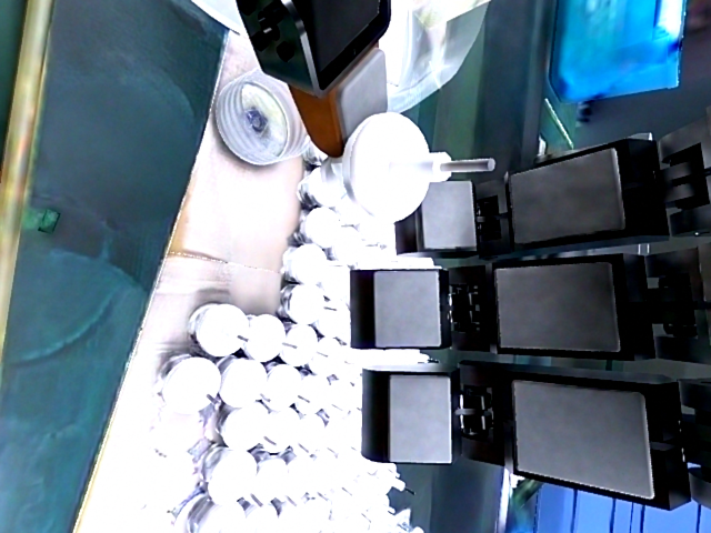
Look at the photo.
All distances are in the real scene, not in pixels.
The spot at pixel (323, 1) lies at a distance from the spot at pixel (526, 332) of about 106 mm.
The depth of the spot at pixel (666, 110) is 1323 mm.
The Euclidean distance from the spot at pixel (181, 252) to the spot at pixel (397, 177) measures 190 mm.
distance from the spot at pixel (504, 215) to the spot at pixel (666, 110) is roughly 1742 mm
